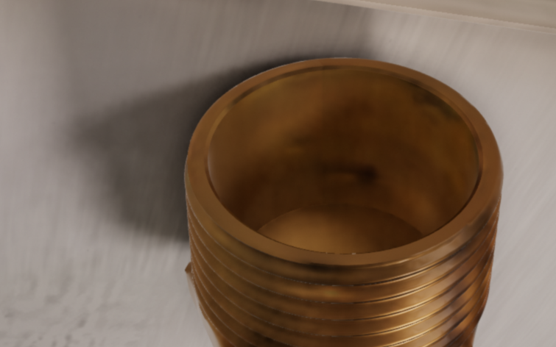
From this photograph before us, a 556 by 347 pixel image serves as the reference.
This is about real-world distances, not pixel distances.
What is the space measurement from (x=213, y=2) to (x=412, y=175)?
1.22 inches

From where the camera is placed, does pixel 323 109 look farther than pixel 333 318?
Yes

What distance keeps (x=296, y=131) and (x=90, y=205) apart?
31 mm

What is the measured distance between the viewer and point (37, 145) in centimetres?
9.1

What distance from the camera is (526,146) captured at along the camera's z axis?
0.10 m

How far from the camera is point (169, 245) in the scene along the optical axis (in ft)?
0.35

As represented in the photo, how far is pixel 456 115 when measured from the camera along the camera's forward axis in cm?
7.7

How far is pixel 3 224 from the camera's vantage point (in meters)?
0.10

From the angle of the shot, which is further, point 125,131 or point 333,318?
point 125,131

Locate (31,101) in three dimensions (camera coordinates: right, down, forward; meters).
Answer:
(-0.028, -0.008, 0.086)

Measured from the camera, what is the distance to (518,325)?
0.14 m

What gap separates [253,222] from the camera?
0.307 ft

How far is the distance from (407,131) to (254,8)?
22 millimetres

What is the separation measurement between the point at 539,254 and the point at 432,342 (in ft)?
0.19

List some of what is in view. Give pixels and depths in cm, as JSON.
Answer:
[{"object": "brass threaded pipe fitting", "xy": [300, 290], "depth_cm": 6.5}]

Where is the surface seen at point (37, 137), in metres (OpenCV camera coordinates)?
(-0.029, -0.004, 0.090)

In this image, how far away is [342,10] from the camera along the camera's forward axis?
0.274ft

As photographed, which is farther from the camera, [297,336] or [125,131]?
[125,131]
